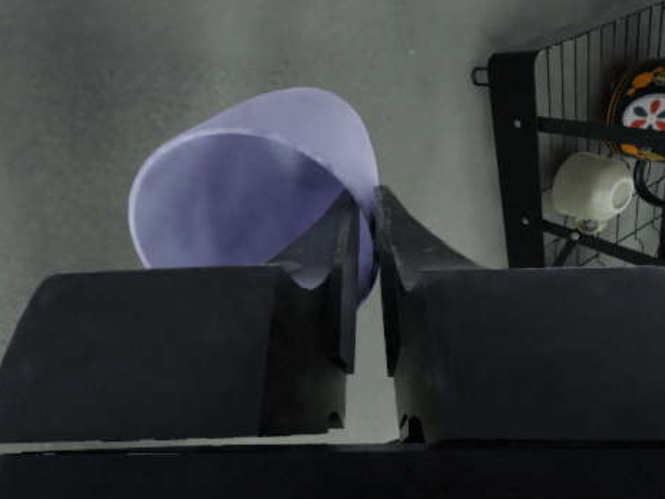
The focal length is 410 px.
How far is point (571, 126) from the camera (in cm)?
30.6
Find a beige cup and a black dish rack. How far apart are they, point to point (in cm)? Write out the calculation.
Beige cup: at (598, 179), depth: about 39.3 cm
Black dish rack: at (516, 149), depth: about 35.8 cm
Gap in the image plane: about 9.5 cm
Depth gap = 39.3 - 35.8 = 3.5 cm
Straight-line distance = sqrt(gap in the image plane^2 + depth gap^2) = sqrt(9.5^2 + 3.5^2) = 10.1 cm
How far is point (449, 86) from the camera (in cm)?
36.7
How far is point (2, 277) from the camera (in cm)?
26.9
